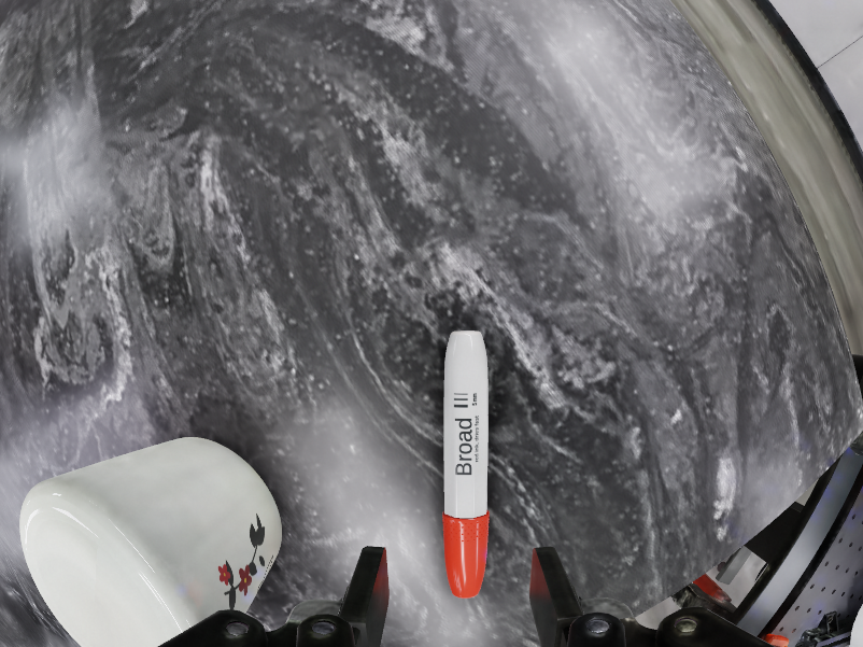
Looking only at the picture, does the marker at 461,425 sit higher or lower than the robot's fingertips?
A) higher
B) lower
A
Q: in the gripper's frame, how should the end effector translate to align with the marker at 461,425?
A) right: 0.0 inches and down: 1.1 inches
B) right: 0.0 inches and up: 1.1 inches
B
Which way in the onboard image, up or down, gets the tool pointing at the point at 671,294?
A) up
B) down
A
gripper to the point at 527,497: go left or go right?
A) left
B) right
B
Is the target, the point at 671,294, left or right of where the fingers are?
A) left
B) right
B
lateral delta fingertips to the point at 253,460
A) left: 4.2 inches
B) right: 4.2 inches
A
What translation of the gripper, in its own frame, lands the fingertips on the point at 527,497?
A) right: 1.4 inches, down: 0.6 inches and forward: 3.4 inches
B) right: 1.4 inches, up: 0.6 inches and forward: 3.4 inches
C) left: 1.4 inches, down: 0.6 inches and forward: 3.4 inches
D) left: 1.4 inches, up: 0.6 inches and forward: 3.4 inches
A
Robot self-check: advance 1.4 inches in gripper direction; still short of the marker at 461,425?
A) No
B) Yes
B
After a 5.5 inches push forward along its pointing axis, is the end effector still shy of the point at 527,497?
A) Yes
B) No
B
